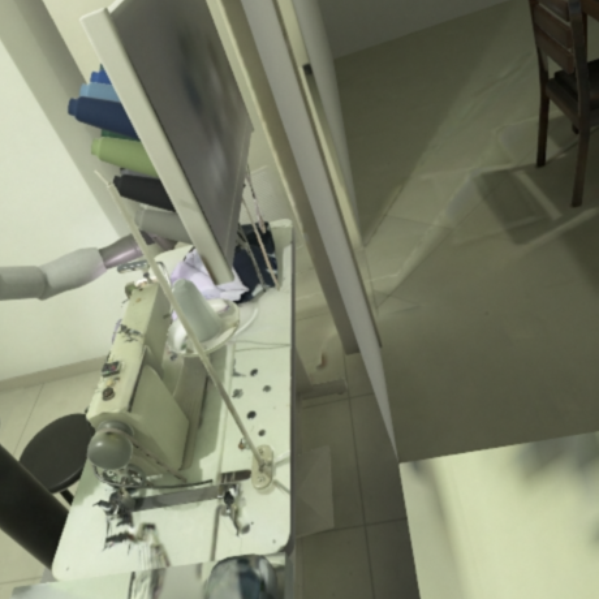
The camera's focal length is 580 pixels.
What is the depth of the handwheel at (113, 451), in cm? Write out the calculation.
Actual size ≈ 8.3 cm
Endpoints: (88, 445), (131, 456)
Size in the image = √((131 - 88)² + (456 - 445)²) = 44 px
Distance from the camera = focal length × actual size / size in the image = 580 × 8.3 / 44 = 109.4 cm
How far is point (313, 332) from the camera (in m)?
2.628
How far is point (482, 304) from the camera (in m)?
2.411
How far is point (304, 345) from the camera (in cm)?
258.3
